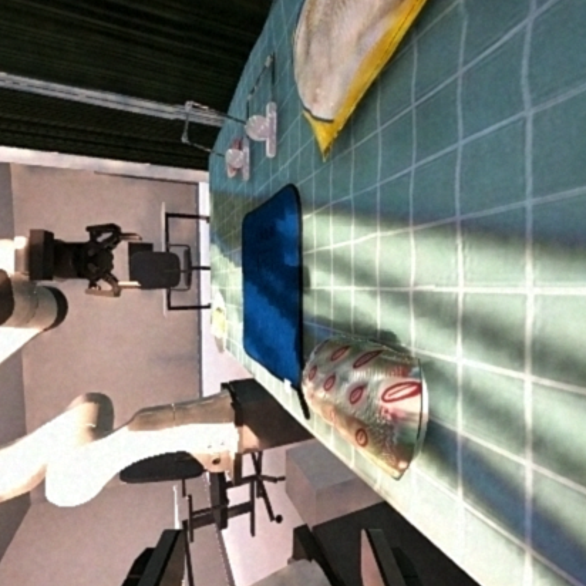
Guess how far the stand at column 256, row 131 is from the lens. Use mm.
471mm.
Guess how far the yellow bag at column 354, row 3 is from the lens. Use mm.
228mm.
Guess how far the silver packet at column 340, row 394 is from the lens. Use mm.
263mm.
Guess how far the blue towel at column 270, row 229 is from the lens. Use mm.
501mm.
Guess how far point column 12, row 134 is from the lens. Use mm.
1130mm.
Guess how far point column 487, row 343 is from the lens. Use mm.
190mm.
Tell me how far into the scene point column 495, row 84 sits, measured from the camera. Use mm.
183mm.
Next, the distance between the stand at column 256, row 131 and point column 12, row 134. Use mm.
1299mm.
